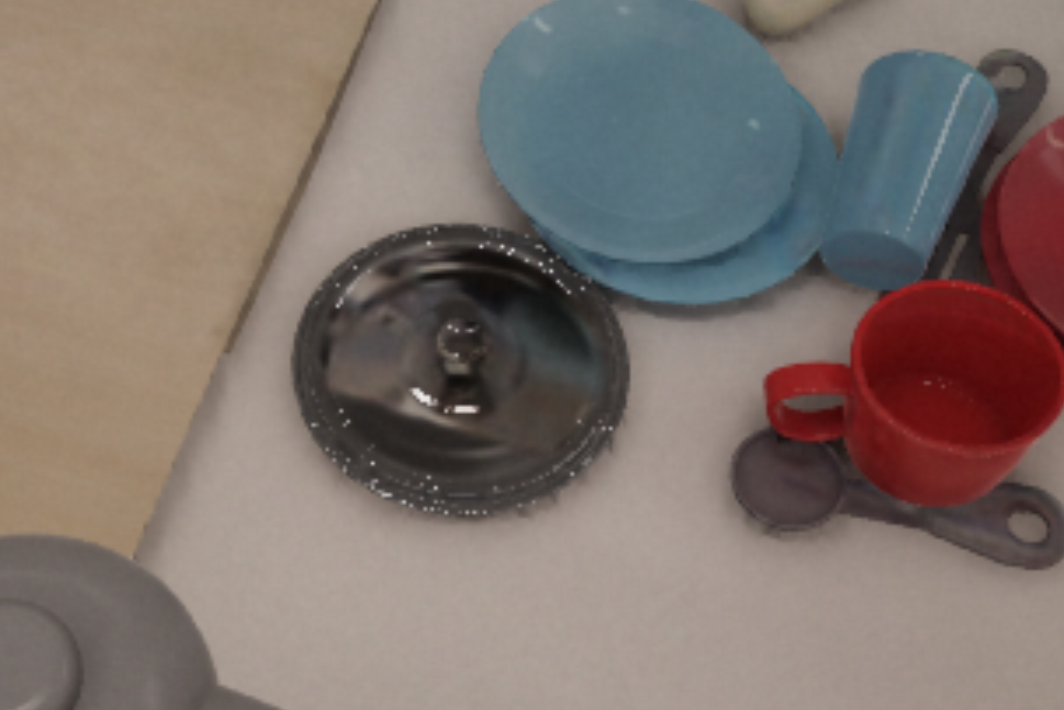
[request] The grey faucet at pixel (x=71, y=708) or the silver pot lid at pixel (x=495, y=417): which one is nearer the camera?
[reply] Going with the grey faucet.
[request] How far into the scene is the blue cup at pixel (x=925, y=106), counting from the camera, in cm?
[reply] It's 48.4 centimetres away.
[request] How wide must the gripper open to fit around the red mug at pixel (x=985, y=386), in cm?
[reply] Just about 6.1 centimetres.
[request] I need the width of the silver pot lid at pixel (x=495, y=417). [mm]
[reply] Approximately 97 millimetres.
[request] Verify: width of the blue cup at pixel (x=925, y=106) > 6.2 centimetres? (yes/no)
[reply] no
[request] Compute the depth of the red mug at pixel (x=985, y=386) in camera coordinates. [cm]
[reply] Around 47.6 centimetres.
